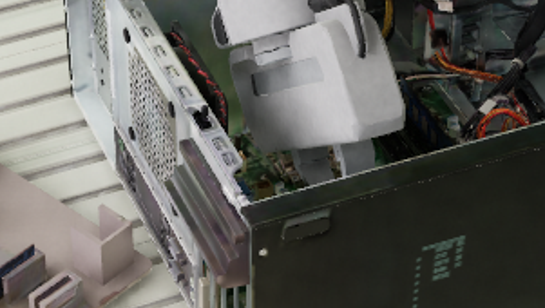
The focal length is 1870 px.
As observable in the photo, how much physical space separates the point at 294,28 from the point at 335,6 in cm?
4.4

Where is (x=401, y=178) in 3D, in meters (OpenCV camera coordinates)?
(0.074, 0.014, 1.088)

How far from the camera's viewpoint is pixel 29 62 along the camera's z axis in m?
1.45

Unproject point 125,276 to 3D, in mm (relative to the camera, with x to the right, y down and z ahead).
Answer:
(-99, 83, 1262)

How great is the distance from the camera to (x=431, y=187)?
3.591ft

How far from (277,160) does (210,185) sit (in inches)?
9.77

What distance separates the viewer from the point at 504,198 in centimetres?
112.6

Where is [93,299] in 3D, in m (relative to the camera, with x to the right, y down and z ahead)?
(-0.120, 0.097, 1.245)

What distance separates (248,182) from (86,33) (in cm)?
16.7

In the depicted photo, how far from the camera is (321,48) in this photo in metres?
1.12

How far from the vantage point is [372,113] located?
110.3cm

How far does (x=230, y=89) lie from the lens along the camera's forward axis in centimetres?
134.1

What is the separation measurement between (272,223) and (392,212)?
0.08 metres

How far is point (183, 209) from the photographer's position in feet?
3.69

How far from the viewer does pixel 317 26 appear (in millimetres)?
1117

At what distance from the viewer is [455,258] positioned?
3.750 ft
